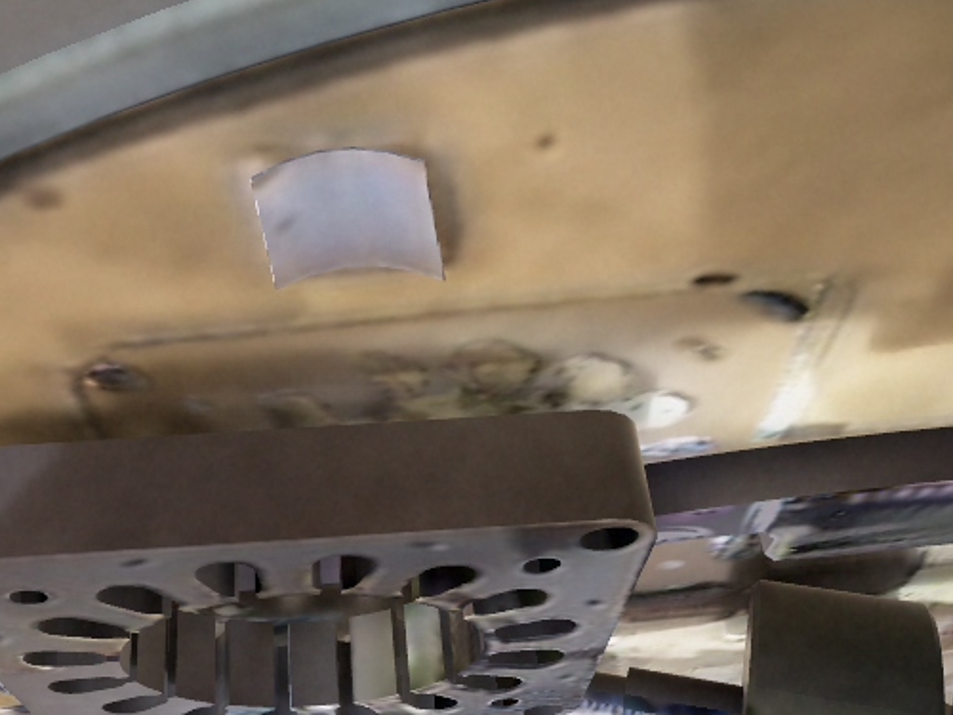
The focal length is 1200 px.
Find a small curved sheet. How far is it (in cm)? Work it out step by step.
Pixel: (296, 218)
Edge pixels: (259, 221), (432, 211)
Size in pixels = √((432 - 259)² + (221 - 211)²) = 173 px
True size ≈ 1.4 cm
Distance = focal length · true size / size in pixels = 1200 · 1.4 / 173 = 9.7 cm
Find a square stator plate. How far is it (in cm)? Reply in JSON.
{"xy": [401, 500], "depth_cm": 11.7}
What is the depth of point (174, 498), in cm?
11.7
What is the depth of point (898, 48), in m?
0.091
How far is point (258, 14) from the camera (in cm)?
8.4
